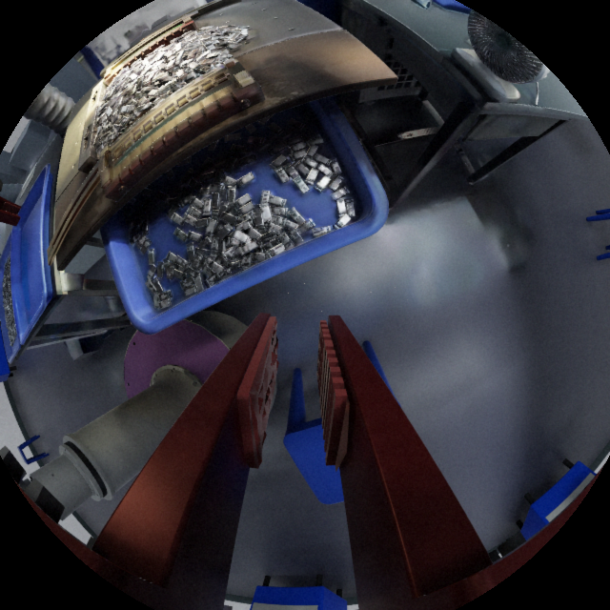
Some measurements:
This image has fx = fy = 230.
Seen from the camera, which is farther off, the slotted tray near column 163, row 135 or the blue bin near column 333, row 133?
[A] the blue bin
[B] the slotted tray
[A] the blue bin
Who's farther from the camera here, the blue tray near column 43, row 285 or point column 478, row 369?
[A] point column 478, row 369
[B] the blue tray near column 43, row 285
[A] point column 478, row 369
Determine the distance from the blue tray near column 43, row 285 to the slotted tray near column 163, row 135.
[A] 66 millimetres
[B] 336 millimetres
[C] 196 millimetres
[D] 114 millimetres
[B] 336 millimetres
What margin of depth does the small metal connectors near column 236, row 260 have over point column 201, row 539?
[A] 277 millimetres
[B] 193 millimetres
[B] 193 millimetres
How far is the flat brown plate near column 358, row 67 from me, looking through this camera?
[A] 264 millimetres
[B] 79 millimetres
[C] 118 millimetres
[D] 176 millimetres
[C] 118 millimetres
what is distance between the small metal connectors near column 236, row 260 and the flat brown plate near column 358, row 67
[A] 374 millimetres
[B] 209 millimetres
[B] 209 millimetres
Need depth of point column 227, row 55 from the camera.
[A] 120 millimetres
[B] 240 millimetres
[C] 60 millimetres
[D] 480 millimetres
[A] 120 millimetres
